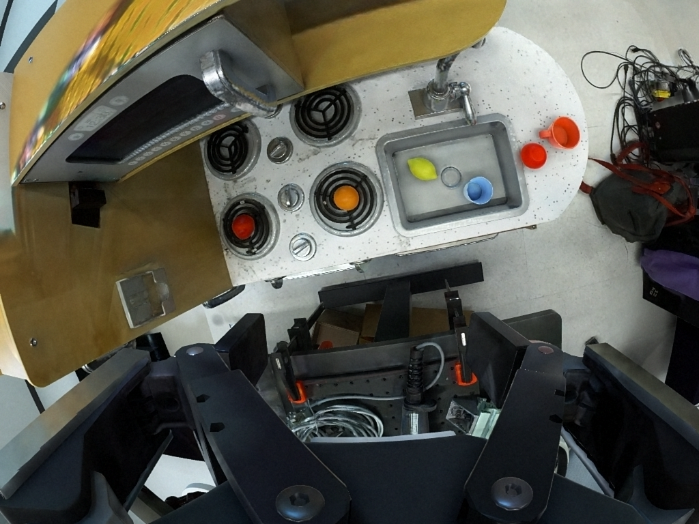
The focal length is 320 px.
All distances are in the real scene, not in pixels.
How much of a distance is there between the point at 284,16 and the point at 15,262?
40.4cm

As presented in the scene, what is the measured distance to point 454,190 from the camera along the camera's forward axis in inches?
22.75

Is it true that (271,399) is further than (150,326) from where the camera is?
Yes

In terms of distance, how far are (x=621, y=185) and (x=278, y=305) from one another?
4.522 feet

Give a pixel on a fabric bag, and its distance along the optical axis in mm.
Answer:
[629,209], 716 mm

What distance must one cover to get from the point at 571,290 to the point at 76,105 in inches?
54.79

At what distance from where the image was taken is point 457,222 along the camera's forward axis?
20.66 inches

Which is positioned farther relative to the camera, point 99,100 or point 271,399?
point 271,399

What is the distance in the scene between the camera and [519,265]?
1044 mm

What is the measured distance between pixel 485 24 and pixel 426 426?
1.695 feet

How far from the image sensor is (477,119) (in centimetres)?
48.2

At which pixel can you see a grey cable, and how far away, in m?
(310, 423), 0.442 m

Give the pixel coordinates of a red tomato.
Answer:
(529,155)

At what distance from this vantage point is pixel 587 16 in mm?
764

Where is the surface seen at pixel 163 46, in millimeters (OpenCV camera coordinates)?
(-125, -145, 151)

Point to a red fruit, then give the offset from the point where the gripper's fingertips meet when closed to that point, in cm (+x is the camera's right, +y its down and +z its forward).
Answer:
[243,225], offset (-19.8, -9.5, 41.6)

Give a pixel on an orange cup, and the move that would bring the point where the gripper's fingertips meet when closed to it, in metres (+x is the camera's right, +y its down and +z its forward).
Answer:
(555,135), offset (0.363, -0.257, 0.324)

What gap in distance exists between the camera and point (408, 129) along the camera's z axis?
1.677ft

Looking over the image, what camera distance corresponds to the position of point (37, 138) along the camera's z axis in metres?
0.177

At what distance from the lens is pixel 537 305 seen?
1055 mm

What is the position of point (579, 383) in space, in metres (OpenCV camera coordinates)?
(0.064, 0.034, 0.067)

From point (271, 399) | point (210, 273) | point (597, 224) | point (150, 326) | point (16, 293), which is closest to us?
point (16, 293)

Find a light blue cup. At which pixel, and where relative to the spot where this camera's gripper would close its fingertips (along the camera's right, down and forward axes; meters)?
[474,193], offset (0.235, -0.162, 0.440)
